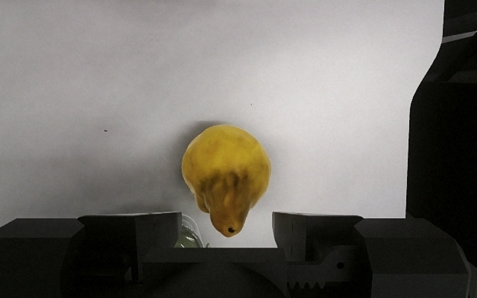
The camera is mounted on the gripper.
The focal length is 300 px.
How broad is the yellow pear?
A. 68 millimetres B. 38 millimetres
A
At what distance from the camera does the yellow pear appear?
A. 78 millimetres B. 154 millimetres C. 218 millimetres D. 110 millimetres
C
